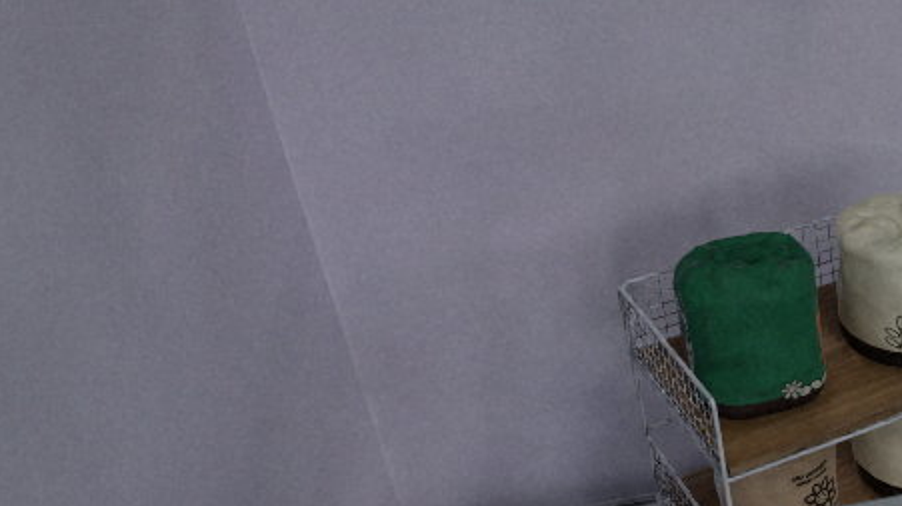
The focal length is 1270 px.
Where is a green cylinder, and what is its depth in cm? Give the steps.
Pixel: (749, 347)
Edges: (735, 236), (771, 413)
Span in pixels = sqrt((771 - 735)**2 + (413 - 236)**2) = 181 px
True span ~ 14.9 cm
Distance = focal length * true span / span in pixels = 1270 * 14.9 / 181 = 104.5 cm
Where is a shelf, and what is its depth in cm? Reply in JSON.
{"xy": [861, 403], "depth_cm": 103.0}
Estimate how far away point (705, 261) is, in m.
1.033
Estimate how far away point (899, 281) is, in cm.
101.3
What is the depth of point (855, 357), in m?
1.085
